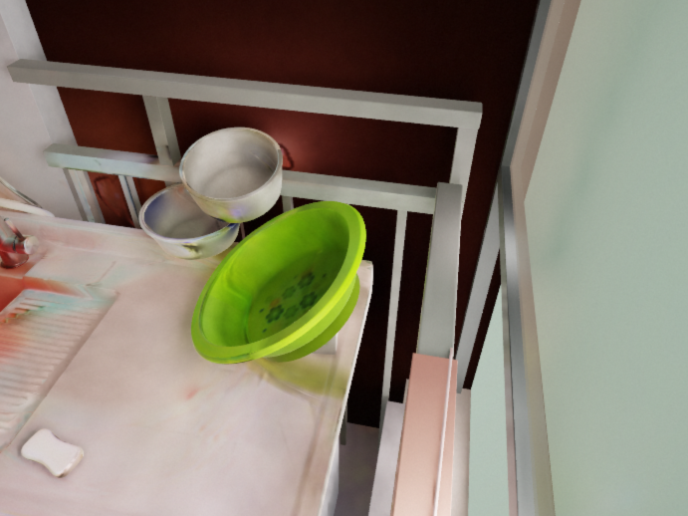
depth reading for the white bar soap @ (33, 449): 818 millimetres
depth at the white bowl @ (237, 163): 1136 millimetres
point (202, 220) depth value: 1184 millimetres
